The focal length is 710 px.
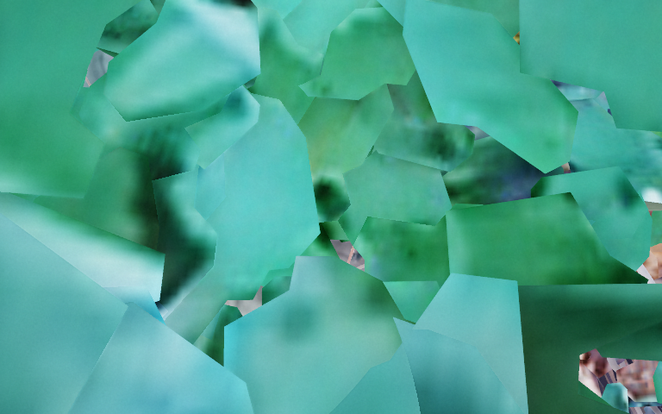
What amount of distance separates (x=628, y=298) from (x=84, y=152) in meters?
0.03

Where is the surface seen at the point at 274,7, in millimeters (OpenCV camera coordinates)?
(-7, -23, 82)

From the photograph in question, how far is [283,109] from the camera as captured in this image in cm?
7.7

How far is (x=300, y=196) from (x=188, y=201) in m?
0.01

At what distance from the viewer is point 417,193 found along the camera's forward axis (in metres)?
0.09

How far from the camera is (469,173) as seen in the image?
0.11 metres

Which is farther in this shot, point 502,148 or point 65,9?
point 502,148

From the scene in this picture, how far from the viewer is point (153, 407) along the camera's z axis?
2.8 cm

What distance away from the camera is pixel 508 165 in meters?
0.11

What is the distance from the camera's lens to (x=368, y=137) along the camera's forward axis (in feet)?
0.29

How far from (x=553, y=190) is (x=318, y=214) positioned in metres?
0.03

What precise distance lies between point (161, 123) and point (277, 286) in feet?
0.07

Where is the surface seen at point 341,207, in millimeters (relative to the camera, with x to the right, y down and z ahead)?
(1, 0, 86)

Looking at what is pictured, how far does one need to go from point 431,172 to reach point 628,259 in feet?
0.09

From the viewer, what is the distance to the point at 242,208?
7.4 centimetres

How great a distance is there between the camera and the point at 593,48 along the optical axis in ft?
0.11

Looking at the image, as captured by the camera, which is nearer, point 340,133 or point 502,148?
point 340,133

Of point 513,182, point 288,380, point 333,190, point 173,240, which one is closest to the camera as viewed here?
point 288,380

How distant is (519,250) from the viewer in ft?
0.22

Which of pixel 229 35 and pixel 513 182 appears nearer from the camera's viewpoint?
pixel 229 35

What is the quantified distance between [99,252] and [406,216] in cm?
5.9

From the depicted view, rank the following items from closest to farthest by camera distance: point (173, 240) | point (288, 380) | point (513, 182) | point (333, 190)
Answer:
point (288, 380), point (173, 240), point (333, 190), point (513, 182)

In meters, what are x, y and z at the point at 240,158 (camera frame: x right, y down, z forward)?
(-0.010, -0.005, 0.075)
